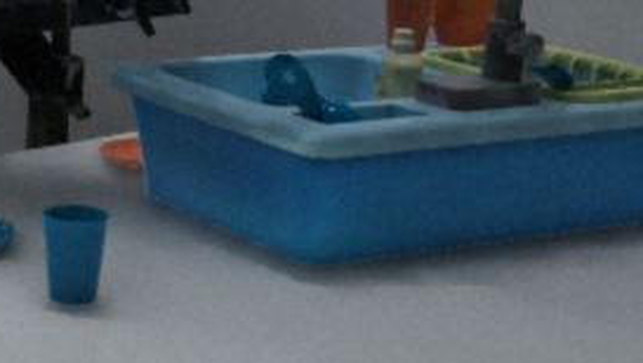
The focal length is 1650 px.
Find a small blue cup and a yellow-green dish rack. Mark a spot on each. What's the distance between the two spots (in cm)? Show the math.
Small blue cup: at (71, 251), depth ≈ 98.9 cm
Yellow-green dish rack: at (592, 93), depth ≈ 116.5 cm
Difference across the image ≈ 38.8 cm
Depth difference = 116.5 - 98.9 = 17.6 cm
Total distance = √(difference across the image² + depth difference²) = √(38.8² + 17.6²) = 42.6 cm
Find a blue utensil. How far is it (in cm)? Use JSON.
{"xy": [302, 97], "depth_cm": 107.0}
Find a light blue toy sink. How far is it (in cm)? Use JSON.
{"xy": [191, 90], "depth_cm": 115.9}
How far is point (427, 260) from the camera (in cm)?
113.1
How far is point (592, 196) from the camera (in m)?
1.21
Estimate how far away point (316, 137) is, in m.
1.04
